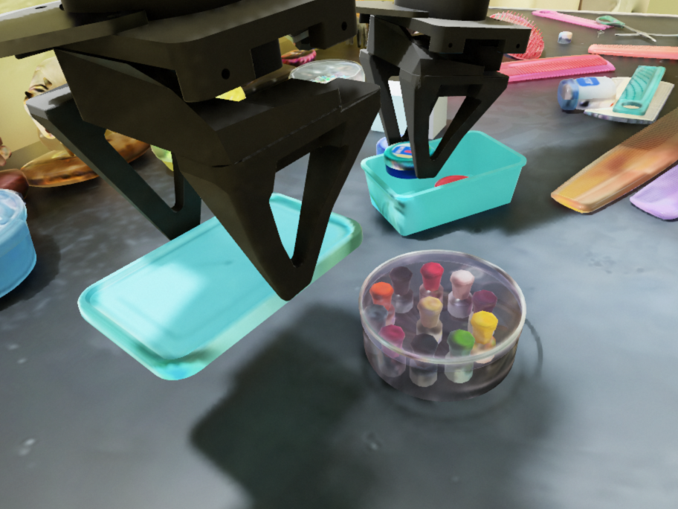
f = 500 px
what's the gap in depth from the small round tin located at (401, 155) to the brown orange comb located at (664, 134)
(in inches)
3.8
What depth would a depth sensor at the camera report for the clear round container located at (430, 382), in inches?
9.4
Please tell me the depth of the blue plastic container located at (1, 210) as seen from the camera. (in inches)
13.4
Range to the purple comb located at (676, 202), in inches?
14.0
